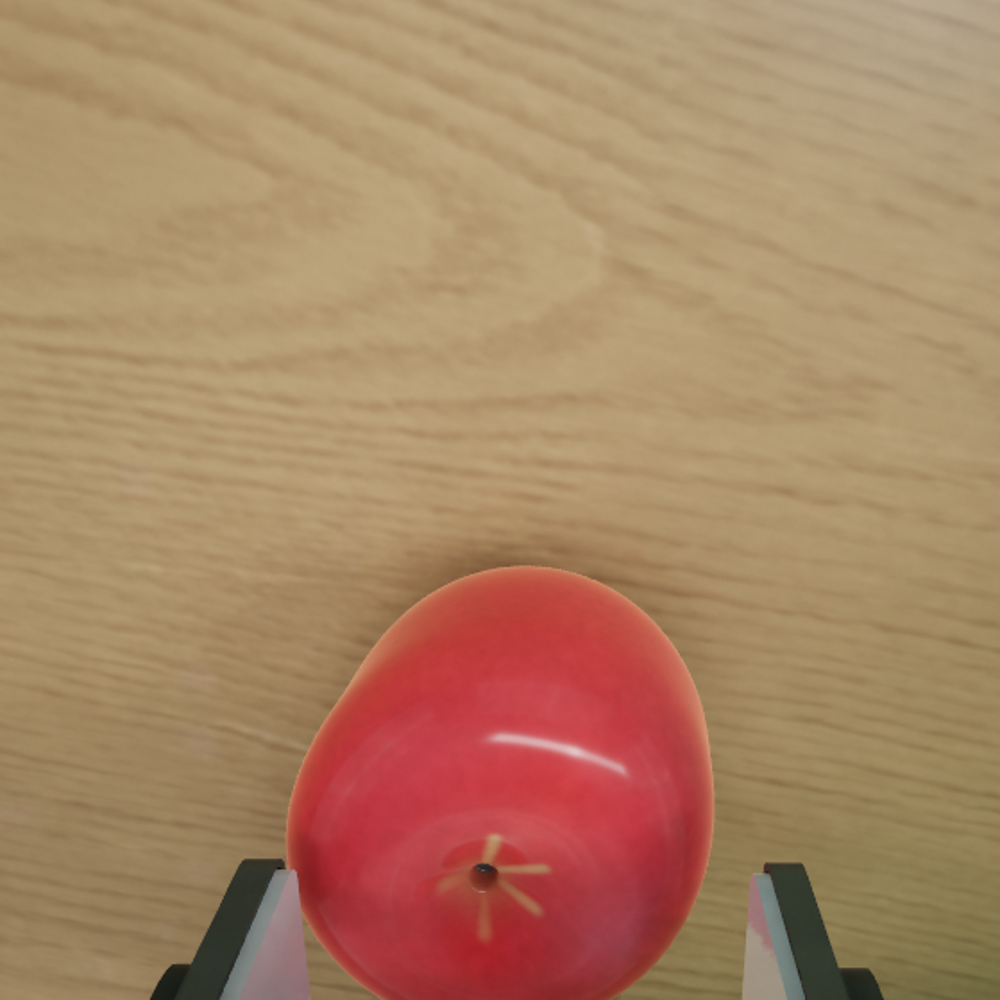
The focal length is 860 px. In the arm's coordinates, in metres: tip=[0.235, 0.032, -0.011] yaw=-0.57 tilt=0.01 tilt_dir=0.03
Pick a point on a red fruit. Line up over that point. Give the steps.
Red fruit: pixel (550, 705)
Where the gripper would land: (522, 886)
Offset right in the image ≈ 0.004 m
Offset up in the image ≈ 0.031 m
Image right, in the arm's axes = (cos(yaw), sin(yaw)) = (cos(-0.57), sin(-0.57)) = (0.842, -0.540)
Image up, in the arm's axes = (-sin(yaw), cos(yaw)) = (0.540, 0.842)
Move = offset right × image right + offset up × image up = 0.004 × (0.842, -0.540) + 0.031 × (0.540, 0.842) = (0.020, 0.024) m
Target = tip + move = (0.235, 0.032) + (0.020, 0.024) = (0.255, 0.056) m
Distance to move = √(0.020² + 0.024²) = 0.031 m
Lined up to begin with (within 0.02 m)? 0.031 ≥ 0.02, so no
